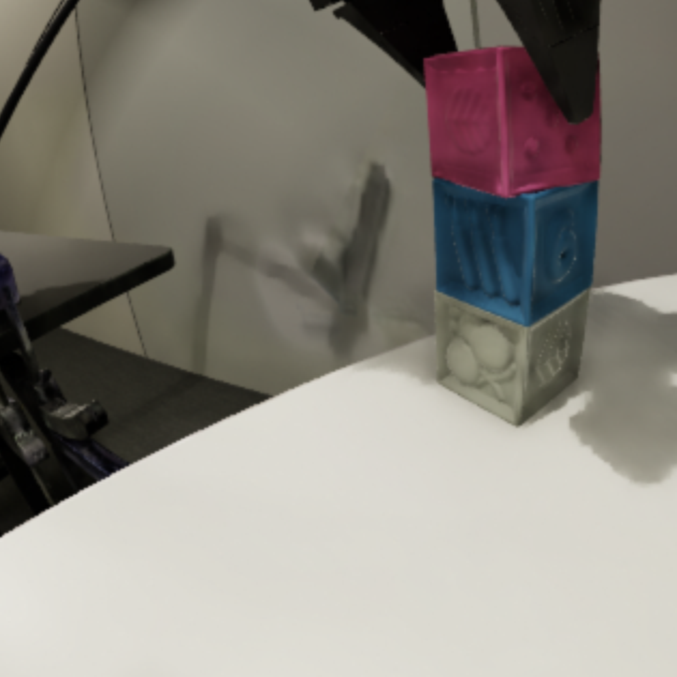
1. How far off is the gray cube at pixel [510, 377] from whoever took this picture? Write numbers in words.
twenty-one centimetres
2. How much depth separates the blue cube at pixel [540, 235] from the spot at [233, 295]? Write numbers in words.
one hundred twenty-one centimetres
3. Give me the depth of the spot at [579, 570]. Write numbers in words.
fourteen centimetres
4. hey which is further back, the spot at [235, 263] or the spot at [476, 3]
the spot at [235, 263]
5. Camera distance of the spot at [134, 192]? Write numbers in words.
one hundred forty centimetres
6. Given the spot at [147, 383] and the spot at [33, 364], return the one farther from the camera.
the spot at [147, 383]
